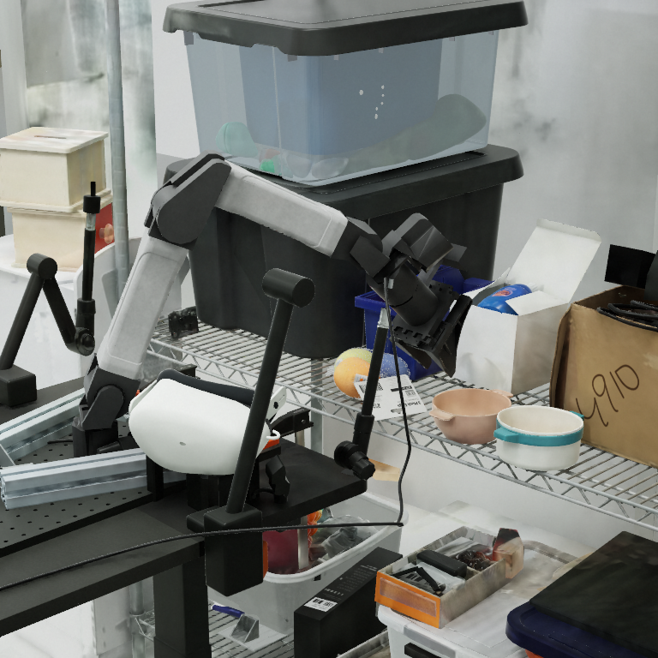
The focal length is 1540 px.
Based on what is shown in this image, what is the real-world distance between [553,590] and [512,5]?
1.01m

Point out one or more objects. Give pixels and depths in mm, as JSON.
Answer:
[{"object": "peach bowl", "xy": [473, 407], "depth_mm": 2367}, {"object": "white bowl", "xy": [535, 439], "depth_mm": 2156}, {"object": "blue bottle", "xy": [497, 305], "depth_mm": 2458}]

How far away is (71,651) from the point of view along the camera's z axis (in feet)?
10.09

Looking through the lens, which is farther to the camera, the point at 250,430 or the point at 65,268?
the point at 65,268

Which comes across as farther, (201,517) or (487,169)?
(487,169)

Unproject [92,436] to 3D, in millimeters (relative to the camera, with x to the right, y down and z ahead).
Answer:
(-321, 146, 2086)

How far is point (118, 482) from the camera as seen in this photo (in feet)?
6.58

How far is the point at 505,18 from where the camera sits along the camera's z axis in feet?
8.75

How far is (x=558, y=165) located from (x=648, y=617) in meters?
1.17

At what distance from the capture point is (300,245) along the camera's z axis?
8.422 ft

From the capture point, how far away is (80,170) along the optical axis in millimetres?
2860

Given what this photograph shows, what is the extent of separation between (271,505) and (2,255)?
3.925ft

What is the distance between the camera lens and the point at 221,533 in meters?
1.83

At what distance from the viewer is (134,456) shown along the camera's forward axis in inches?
79.47

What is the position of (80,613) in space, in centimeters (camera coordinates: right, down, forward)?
(-48.8, 55.7, 301.5)

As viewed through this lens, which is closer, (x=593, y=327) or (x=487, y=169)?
(x=593, y=327)

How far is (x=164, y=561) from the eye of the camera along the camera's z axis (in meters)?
1.86

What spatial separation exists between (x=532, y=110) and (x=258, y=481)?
1570mm
